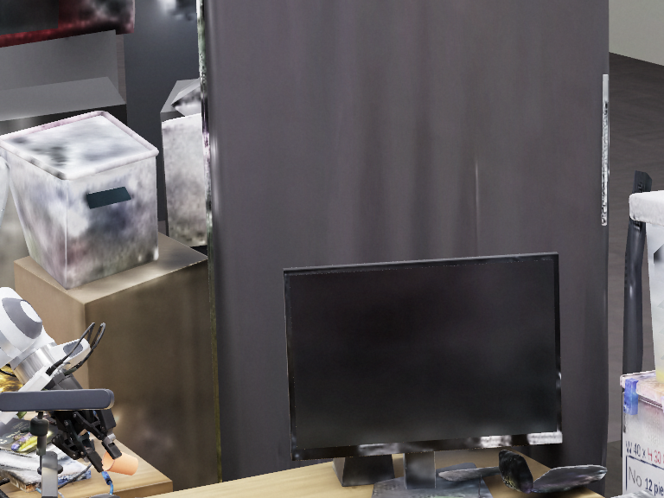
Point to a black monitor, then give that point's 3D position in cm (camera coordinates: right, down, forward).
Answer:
(455, 358), at (22.3, 19.8, 439.2)

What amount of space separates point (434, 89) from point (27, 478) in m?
1.164

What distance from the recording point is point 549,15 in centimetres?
462.6

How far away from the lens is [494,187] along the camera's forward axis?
4.907 meters

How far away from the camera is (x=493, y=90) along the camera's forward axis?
486.0cm

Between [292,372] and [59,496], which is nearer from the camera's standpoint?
[292,372]

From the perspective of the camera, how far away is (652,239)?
14.455 ft

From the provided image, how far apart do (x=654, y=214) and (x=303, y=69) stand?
148.5cm

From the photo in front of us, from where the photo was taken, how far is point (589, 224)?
4597 millimetres

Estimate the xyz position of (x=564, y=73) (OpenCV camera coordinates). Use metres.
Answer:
(0.440, -0.333, 4.603)

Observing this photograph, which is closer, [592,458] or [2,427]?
[592,458]

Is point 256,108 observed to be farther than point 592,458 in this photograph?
Yes

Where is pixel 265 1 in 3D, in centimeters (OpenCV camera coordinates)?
(-15.7, -59.0, 578.9)

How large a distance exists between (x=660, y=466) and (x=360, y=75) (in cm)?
132.8

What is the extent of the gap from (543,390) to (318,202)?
137.0 cm

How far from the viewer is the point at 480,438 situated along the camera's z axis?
4430 millimetres

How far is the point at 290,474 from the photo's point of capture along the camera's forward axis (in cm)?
467.4

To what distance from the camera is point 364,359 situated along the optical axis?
437.5 cm
